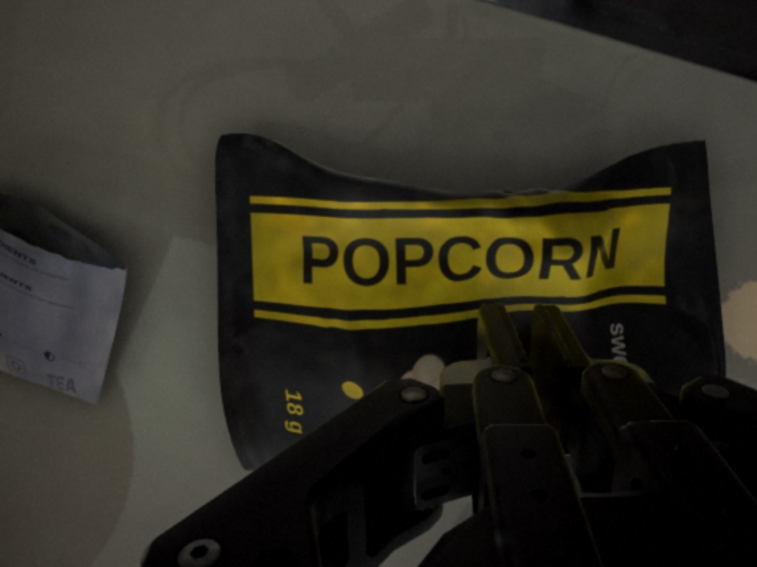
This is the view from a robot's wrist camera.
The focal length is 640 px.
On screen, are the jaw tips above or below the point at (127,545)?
Above
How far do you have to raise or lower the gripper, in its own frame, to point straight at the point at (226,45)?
Up by 0.073 m
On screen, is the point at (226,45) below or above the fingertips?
Above
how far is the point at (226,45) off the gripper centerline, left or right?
Left by 0.089 m
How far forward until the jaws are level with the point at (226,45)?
About 0.072 m
